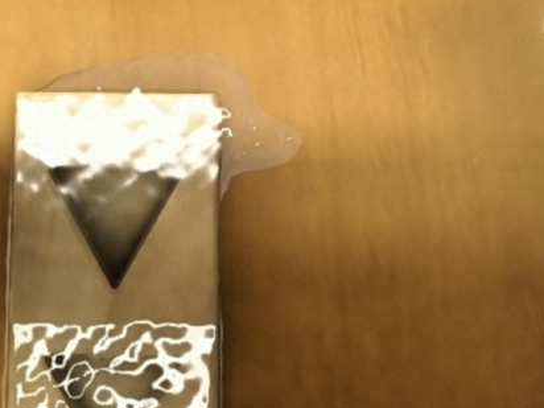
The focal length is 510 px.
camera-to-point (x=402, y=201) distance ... 17 centimetres
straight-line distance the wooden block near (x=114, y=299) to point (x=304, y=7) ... 10 centimetres
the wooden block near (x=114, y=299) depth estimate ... 13 centimetres
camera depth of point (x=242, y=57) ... 15 centimetres
